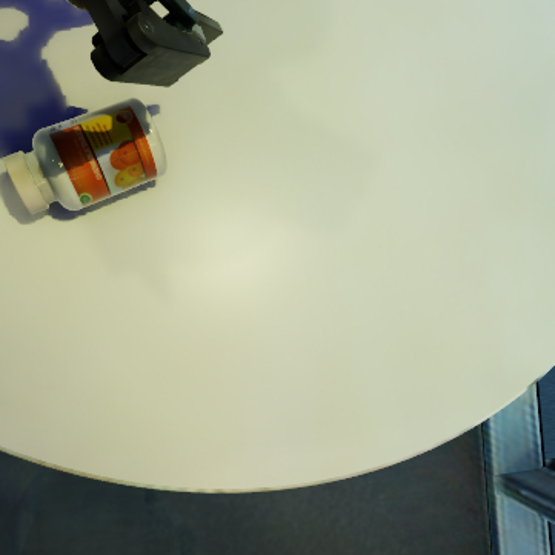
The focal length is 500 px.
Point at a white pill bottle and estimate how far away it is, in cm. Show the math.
Pixel: (74, 156)
Edges: (34, 179), (156, 130)
Apparent size = √((156 - 34)² + (179 - 130)²) = 131 px
Actual size ≈ 8.3 cm
Depth = focal length × actual size / apparent size = 500 × 8.3 / 131 = 31.7 cm
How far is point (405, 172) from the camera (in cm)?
42.6
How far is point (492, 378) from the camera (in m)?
0.43
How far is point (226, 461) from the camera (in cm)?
36.8
